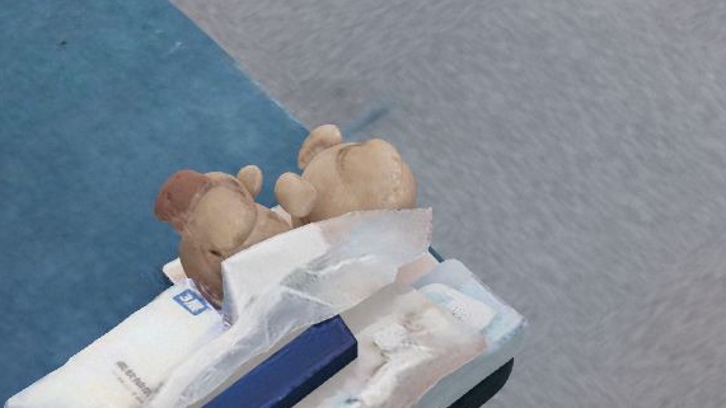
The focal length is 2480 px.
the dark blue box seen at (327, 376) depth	7.3 feet
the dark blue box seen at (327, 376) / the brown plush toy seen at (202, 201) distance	0.7 feet
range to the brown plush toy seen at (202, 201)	7.5 feet
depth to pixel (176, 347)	7.4 feet
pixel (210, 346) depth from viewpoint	7.4 feet
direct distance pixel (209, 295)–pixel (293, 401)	0.6 feet
